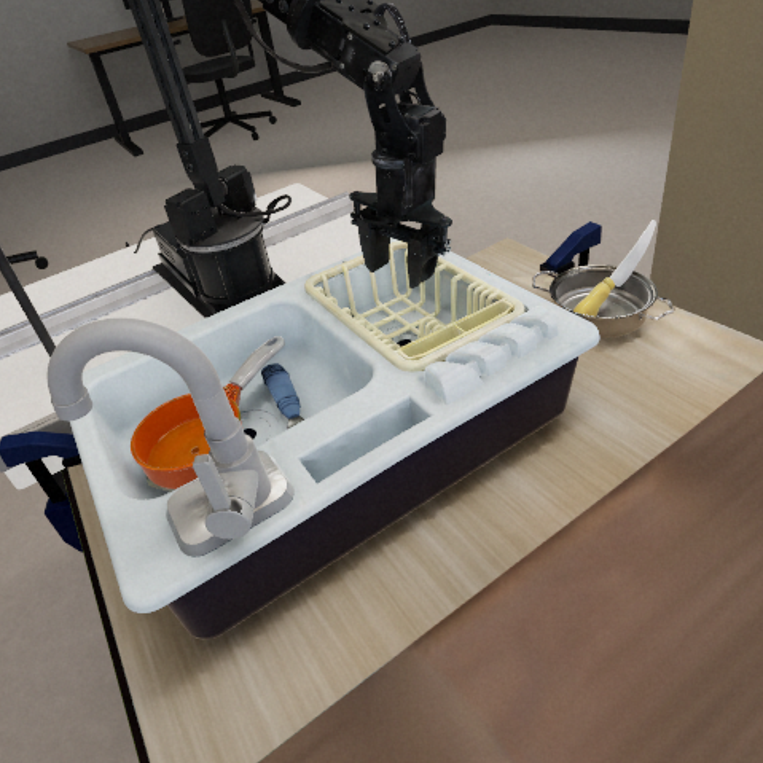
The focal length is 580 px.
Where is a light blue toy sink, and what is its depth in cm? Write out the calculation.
Location: (371, 413)
Endpoints: (93, 501), (587, 321)
Span in pixels = √((587 - 93)² + (501 - 321)²) = 526 px
Real span ≈ 39.3 cm
Depth = focal length × real span / span in pixels = 580 × 39.3 / 526 = 43.3 cm
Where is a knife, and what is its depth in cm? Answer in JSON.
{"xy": [594, 300], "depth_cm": 58.5}
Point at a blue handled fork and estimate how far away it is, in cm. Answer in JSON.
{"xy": [289, 408], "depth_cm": 51.6}
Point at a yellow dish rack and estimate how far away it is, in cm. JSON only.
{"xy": [457, 336], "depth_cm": 47.4}
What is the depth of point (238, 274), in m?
0.654
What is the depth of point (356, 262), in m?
0.604
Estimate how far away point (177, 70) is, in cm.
56.6
